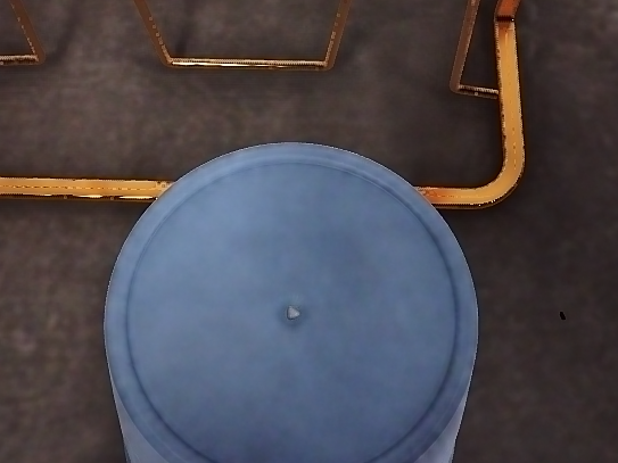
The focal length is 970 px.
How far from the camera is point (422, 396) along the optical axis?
0.14 m

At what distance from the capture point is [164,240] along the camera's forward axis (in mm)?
149

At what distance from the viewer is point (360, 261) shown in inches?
5.85

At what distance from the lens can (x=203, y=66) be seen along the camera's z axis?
0.27 metres

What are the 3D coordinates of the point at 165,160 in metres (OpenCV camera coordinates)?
(-0.040, -0.019, 0.269)

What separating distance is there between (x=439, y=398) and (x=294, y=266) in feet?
0.10

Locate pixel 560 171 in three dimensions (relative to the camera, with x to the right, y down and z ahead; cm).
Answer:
(7.0, -1.7, 27.1)

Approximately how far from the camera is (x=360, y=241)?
0.15m

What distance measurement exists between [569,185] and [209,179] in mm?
147

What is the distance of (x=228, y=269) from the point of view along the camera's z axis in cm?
14.8

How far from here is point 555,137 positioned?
27.4cm

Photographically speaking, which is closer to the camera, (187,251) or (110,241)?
(187,251)

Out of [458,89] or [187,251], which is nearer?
[187,251]

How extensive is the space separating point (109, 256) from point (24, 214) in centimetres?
2.6

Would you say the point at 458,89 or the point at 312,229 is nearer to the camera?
the point at 312,229

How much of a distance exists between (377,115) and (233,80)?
42 millimetres

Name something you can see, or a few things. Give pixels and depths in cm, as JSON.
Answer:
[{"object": "blue cup", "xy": [268, 405], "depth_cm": 14.1}]

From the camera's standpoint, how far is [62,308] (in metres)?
0.26
